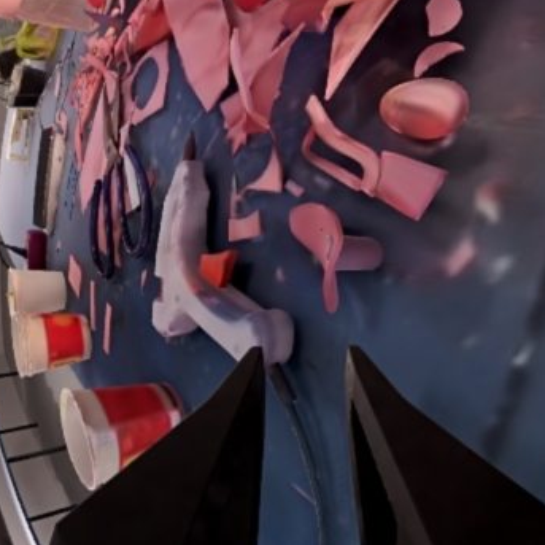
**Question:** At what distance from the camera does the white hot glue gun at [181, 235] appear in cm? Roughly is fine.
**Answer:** 24 cm

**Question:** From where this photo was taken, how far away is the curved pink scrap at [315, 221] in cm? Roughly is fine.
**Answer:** 17 cm

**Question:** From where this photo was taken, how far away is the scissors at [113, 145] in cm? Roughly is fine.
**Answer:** 35 cm

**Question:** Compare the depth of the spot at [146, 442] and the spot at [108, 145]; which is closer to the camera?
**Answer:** The spot at [146, 442]

